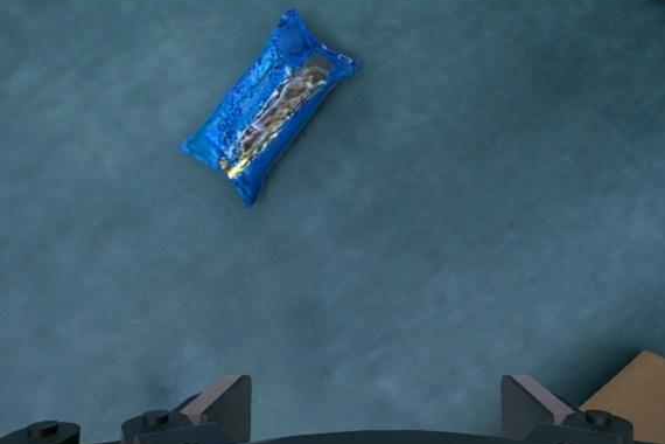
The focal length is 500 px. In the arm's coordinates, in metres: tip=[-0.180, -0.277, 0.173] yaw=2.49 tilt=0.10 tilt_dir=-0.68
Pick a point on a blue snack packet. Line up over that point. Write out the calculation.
Blue snack packet: at (264, 101)
Spot straight below the gripper: (401, 321)
Error right in the image ≈ -0.081 m
Error up in the image ≈ 0.136 m
Image right, in the arm's axes = (cos(yaw), sin(yaw)) = (cos(2.49), sin(2.49)) = (-0.795, 0.606)
Image up, in the arm's axes = (-sin(yaw), cos(yaw)) = (-0.606, -0.795)
Move = error right × image right + error up × image up = -0.081 × (-0.795, 0.606) + 0.136 × (-0.606, -0.795) = (-0.018, -0.157) m
Target = tip + move = (-0.180, -0.277) + (-0.018, -0.157) = (-0.198, -0.434) m
Distance to move = √((-0.018)² + (-0.157)²) = 0.158 m
Already lined up (within 0.02 m)? 0.158 ≥ 0.02, so no
